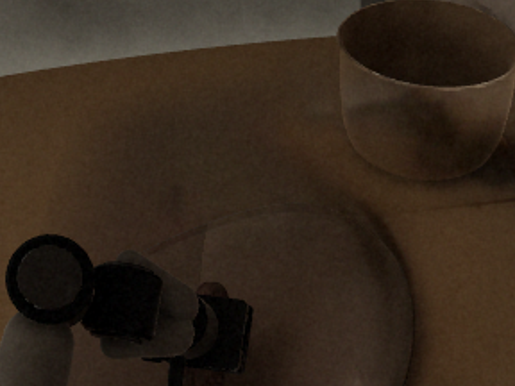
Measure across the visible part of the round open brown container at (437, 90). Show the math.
True size ~ 29.3 cm
Edge pixels: (339, 89), (514, 89)
Size in the image = 514 - 339 = 175 px
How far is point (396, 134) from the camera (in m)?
0.962
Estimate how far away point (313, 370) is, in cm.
68.2
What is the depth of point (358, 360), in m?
0.707
